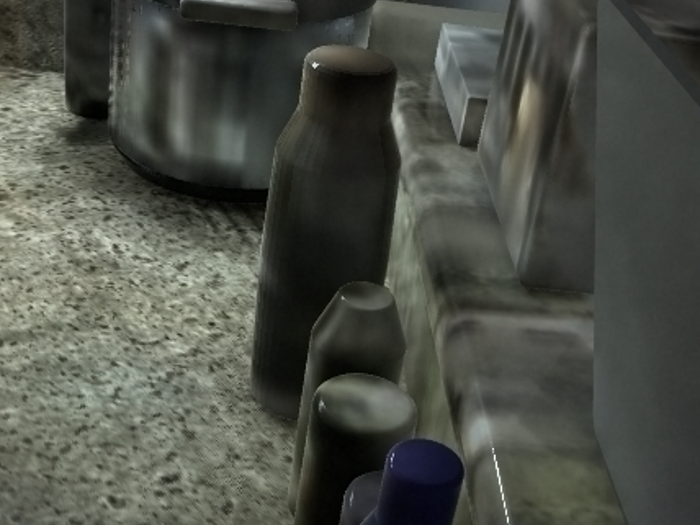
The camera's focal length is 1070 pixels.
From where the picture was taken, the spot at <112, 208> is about 896 millimetres away.
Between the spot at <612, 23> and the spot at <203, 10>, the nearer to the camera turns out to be the spot at <612, 23>.
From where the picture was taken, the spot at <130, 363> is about 711 millimetres away.
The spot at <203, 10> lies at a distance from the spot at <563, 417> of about 454 millimetres.
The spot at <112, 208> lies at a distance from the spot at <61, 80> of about 287 millimetres.
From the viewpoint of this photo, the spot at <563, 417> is 518 millimetres away.
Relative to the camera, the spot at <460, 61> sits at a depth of 841 millimetres.
